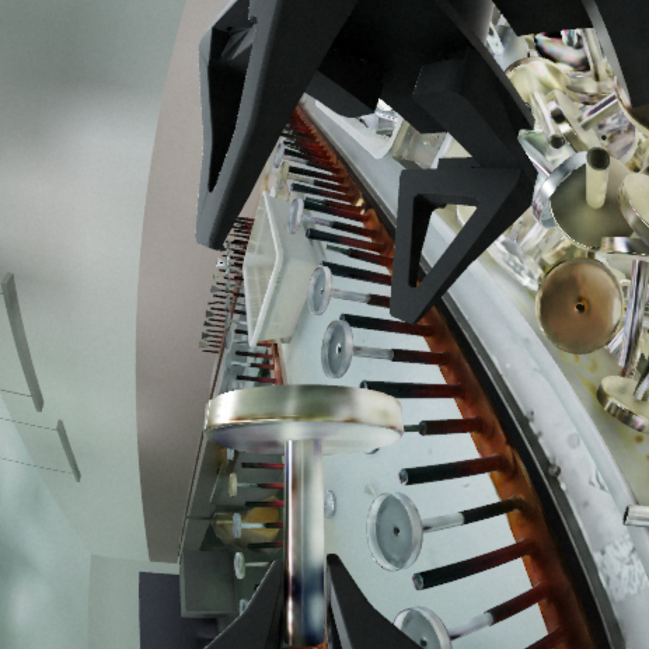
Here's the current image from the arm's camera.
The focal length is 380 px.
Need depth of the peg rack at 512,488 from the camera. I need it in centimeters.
roughly 34.1 centimeters
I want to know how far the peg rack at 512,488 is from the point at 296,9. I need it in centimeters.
roughly 41.8 centimeters
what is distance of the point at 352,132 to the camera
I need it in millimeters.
roughly 631 millimeters
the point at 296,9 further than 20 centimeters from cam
no
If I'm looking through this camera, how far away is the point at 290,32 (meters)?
roughly 0.068 meters
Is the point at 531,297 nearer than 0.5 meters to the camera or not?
yes
